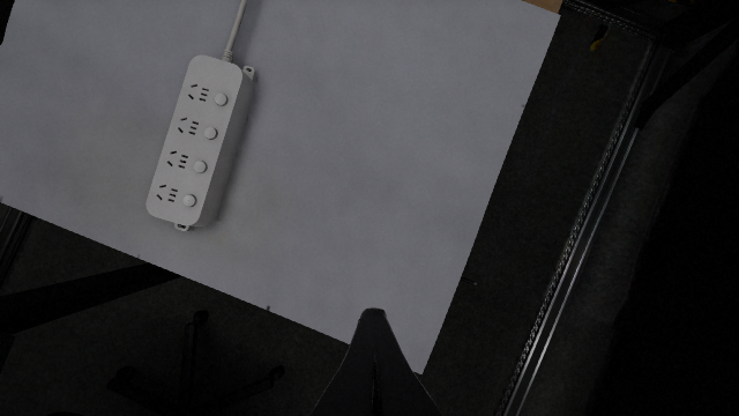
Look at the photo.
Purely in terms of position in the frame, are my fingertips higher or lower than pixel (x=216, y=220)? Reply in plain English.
In the frame, the fingertips appear lower than pixel (x=216, y=220).

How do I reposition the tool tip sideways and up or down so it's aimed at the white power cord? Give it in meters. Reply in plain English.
Adjust 0.172 meters to the left and 0.153 meters up.

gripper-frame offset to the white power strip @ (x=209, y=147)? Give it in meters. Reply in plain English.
0.192 meters to the left, 0.029 meters up and 0.229 meters forward from the fingertips.

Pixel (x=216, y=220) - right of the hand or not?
No.

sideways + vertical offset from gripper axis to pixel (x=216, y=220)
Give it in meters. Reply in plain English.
The sideways and vertical offset from the gripper's axis to pixel (x=216, y=220) is 0.202 meters to the left and 0.064 meters down.

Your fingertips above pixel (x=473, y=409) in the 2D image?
Yes.

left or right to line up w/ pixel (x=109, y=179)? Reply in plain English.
Left for pixel (x=109, y=179).

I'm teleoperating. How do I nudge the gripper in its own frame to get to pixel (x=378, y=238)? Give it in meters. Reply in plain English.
In the end effector's own frame, reaching pixel (x=378, y=238) takes a move of 0.010 meters to the right, 0.085 meters down and 0.210 meters forward.

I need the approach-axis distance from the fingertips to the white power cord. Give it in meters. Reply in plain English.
Roughly 0.292 meters ahead of the tips.

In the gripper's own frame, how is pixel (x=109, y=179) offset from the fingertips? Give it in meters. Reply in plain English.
Measured from the fingertips in the gripper frame, pixel (x=109, y=179) lies 0.345 meters to the left, 0.015 meters down and 0.244 meters forward.

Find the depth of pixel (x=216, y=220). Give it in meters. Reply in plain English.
Roughly 0.323 meters from the viewpoint.

